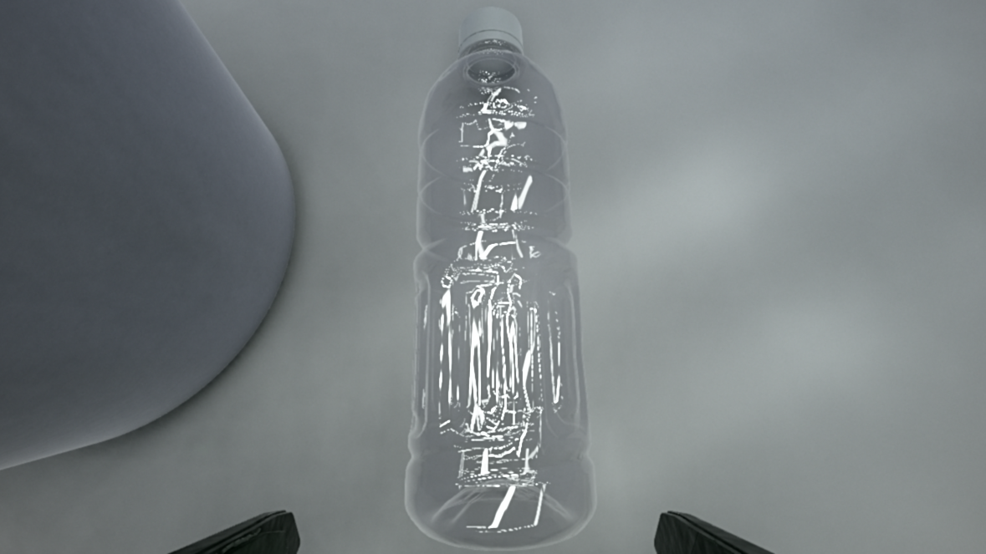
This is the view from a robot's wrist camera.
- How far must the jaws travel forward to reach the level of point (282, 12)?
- approximately 219 mm
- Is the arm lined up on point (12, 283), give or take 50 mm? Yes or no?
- no
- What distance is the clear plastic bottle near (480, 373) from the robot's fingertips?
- approximately 36 mm
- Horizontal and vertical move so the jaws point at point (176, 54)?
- left by 86 mm, then up by 96 mm
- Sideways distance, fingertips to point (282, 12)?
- left by 119 mm
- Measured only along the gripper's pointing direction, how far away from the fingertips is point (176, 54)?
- approximately 65 mm
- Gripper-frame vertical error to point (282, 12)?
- up by 124 mm
